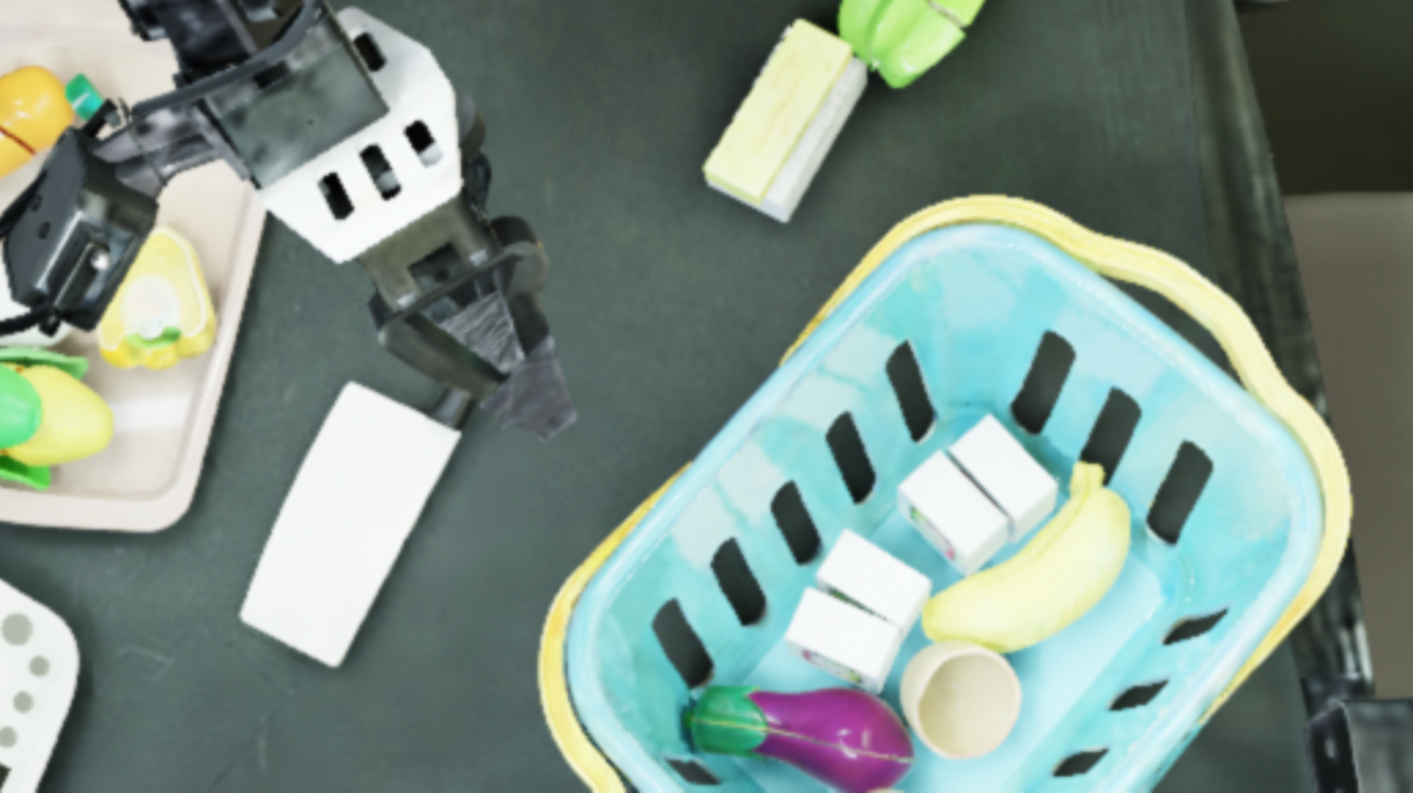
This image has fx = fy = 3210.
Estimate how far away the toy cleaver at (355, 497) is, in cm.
126.7
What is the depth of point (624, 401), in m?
1.274
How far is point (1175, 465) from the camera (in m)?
1.228
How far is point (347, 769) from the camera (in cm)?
123.2
